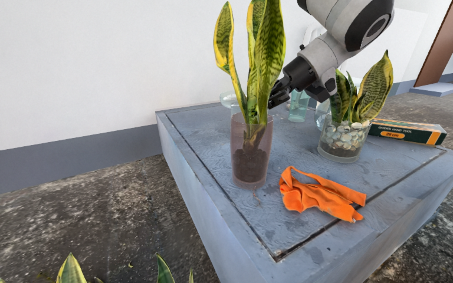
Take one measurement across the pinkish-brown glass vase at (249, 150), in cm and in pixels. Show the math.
Physical span ~ 10.2 cm
Edges: (230, 150), (270, 152)
Span in the image = sqrt((270 - 230)**2 + (152 - 150)**2) = 40 px
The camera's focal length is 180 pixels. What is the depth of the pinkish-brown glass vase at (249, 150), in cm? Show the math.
Distance = focal length * physical span / span in the image = 180 * 10.2 / 40 = 45.9 cm
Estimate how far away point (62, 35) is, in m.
0.813
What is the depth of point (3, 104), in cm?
81.0
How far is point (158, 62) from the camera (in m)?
1.033
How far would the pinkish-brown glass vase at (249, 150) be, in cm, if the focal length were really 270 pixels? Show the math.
Distance = focal length * physical span / span in the image = 270 * 10.2 / 40 = 68.8 cm
